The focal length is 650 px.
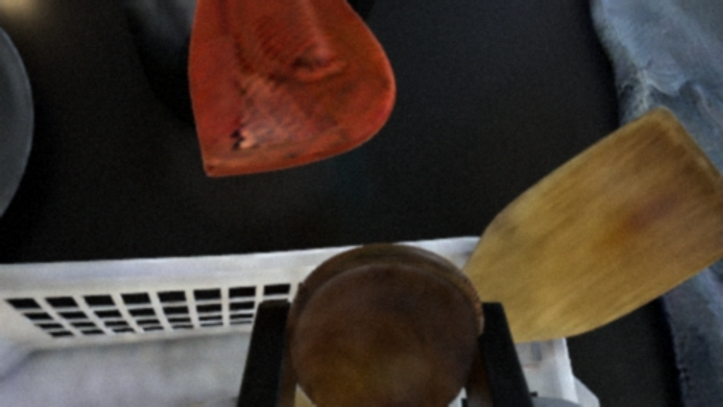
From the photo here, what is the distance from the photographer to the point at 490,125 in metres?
0.417

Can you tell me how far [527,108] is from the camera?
0.426 meters

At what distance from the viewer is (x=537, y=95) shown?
430mm

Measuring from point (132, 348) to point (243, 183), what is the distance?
10.8 cm

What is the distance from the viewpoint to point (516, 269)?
25.4 cm

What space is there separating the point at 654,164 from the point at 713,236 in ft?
0.109

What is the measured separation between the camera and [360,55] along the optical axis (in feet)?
0.606

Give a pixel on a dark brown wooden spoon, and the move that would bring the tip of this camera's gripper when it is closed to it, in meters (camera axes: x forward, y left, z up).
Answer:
(367, 339), offset (0.001, 0.003, -0.001)

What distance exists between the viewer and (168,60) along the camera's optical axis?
312mm

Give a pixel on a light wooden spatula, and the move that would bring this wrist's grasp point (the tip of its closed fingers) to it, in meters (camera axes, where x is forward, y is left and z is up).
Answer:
(600,253), offset (0.101, -0.086, 0.010)

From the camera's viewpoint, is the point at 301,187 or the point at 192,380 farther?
the point at 301,187

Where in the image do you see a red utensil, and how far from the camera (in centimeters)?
(250, 84), 17.2 centimeters

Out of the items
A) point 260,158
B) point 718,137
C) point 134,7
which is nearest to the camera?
point 260,158

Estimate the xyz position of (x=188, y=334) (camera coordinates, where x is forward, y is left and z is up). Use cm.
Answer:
(33.8, 8.9, -6.7)

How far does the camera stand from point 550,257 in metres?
0.251

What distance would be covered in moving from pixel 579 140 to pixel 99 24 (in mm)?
308

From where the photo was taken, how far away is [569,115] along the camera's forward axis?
43.0 centimetres

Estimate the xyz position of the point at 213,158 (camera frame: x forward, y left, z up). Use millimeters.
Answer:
(151, 34, 10)

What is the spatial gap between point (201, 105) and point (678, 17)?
404 millimetres

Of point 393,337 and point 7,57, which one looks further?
point 7,57
